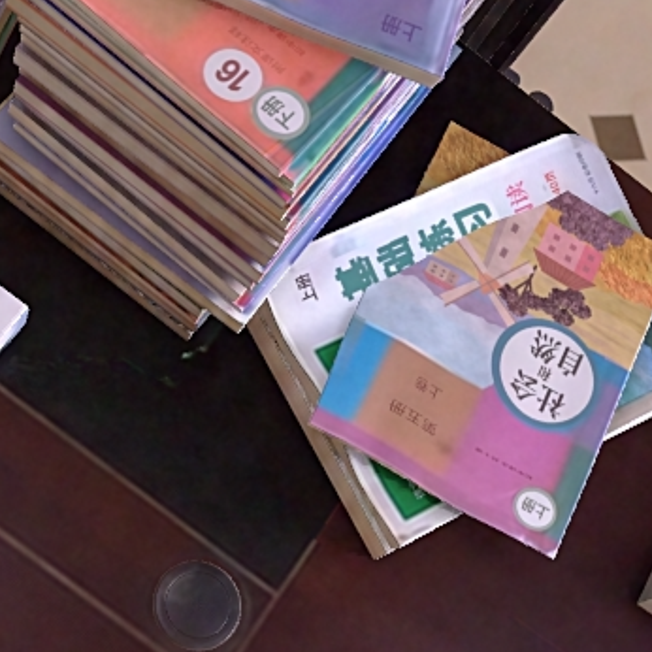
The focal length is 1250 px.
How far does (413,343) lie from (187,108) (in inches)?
10.49

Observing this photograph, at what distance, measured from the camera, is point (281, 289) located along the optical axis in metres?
0.827

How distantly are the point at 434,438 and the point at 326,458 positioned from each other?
0.072 m

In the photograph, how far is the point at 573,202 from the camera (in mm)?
926

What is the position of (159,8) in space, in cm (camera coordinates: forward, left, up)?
(64.3, 8.4, 15.9)

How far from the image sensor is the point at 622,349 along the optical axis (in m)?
0.889

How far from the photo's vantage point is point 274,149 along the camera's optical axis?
631 mm

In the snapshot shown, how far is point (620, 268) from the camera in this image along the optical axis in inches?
36.05

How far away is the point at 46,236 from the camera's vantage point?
84.0cm

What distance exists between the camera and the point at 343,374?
82.0 centimetres

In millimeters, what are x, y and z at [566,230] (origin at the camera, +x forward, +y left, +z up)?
(915, -170, 66)

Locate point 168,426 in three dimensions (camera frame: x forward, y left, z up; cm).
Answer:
(81.7, 10.4, -6.6)

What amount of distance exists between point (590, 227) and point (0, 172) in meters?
0.415

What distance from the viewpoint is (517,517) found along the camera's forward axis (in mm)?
817

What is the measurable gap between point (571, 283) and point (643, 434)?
0.132m

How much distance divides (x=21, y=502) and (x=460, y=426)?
29.0 centimetres

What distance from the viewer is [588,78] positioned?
2.085 meters
